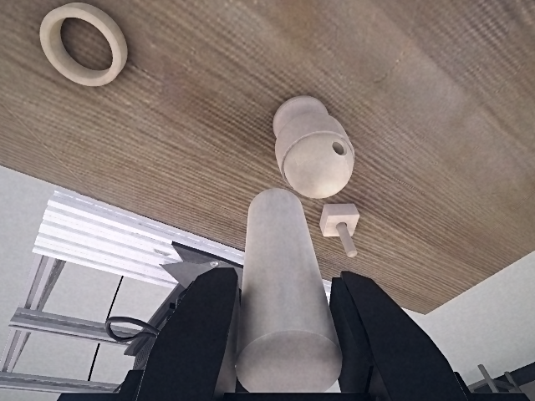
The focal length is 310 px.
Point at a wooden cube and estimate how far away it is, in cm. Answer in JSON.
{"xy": [328, 227], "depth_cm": 28.7}
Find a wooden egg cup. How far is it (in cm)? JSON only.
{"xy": [304, 117], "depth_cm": 18.8}
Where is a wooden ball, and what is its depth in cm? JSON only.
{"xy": [321, 166], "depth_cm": 16.9}
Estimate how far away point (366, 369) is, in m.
0.066
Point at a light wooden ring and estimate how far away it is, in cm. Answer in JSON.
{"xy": [108, 27], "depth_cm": 16.8}
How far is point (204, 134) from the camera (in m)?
0.231
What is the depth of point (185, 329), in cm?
7.1
